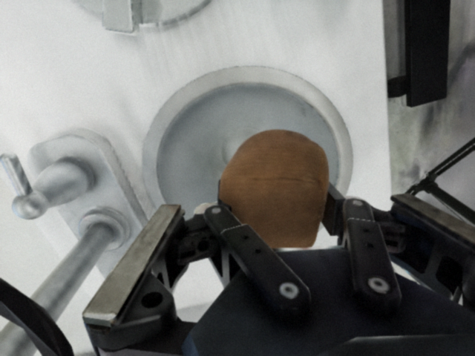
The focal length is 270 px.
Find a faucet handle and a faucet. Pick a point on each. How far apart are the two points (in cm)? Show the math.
Faucet handle: pixel (64, 189), depth ≈ 17.1 cm
Faucet: pixel (77, 271), depth ≈ 16.5 cm
Gap in the image plane ≈ 5.2 cm
Depth gap = 17.1 − 16.5 = 0.6 cm
Straight-line distance = √(gap in the image plane² + depth gap²) = √(5.2² + 0.6²) = 5.2 cm
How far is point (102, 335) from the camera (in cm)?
6.9
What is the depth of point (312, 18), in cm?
16.7
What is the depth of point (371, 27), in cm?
16.9
